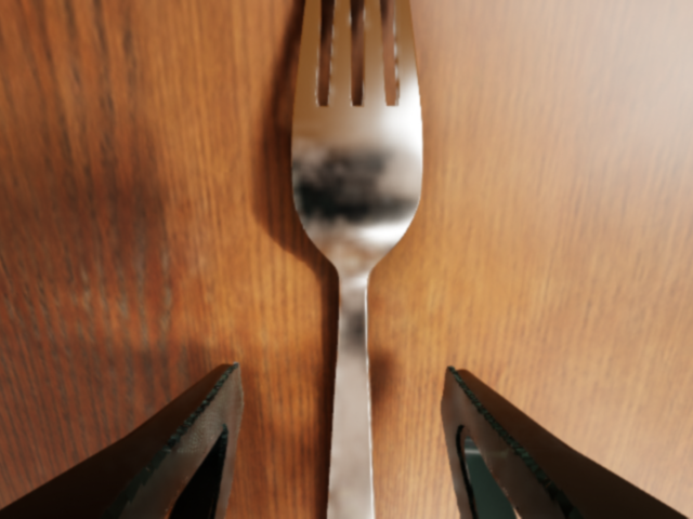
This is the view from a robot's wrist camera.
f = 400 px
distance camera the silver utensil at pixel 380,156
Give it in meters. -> 0.079 m
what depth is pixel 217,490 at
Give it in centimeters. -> 7.8 cm
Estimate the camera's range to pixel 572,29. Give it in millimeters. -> 88 mm
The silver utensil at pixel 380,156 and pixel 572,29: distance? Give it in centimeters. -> 5.2 cm
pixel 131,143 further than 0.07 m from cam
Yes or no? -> Yes
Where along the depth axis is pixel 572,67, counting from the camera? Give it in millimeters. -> 90 mm
